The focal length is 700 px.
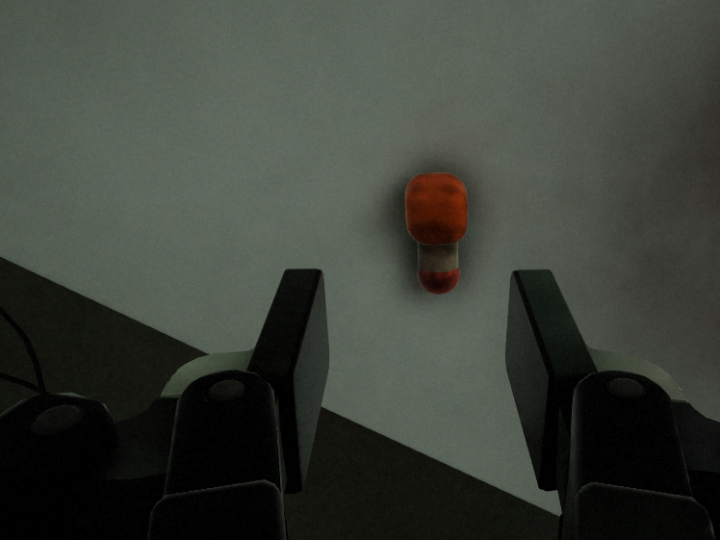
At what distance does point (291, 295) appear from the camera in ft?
0.383

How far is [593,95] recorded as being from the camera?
0.179 meters

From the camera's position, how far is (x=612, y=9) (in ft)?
0.553

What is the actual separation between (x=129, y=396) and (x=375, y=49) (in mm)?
1163

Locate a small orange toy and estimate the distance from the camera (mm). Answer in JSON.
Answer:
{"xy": [427, 192], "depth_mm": 181}

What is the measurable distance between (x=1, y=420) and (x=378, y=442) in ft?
3.823

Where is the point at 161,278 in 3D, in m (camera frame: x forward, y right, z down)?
(0.223, -0.062, 0.003)

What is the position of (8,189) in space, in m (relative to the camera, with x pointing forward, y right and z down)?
(0.216, -0.104, -0.024)

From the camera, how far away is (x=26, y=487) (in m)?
0.076

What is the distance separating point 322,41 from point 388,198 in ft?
0.151

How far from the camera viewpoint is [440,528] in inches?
50.74

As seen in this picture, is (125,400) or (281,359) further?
(125,400)

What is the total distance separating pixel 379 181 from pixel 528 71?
50 millimetres

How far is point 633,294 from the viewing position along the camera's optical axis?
203 mm

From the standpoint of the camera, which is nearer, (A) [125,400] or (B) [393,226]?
(B) [393,226]

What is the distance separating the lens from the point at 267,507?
0.064m

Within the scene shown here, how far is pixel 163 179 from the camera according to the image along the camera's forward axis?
8.16 inches
